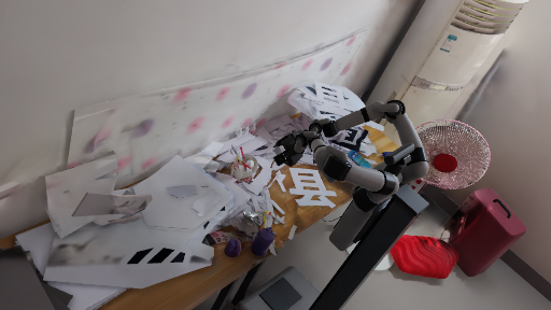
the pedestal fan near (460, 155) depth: 9.5 ft.
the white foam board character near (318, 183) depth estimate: 9.1 ft.
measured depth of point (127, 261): 6.6 ft.
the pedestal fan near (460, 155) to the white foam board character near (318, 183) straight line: 2.6 ft.
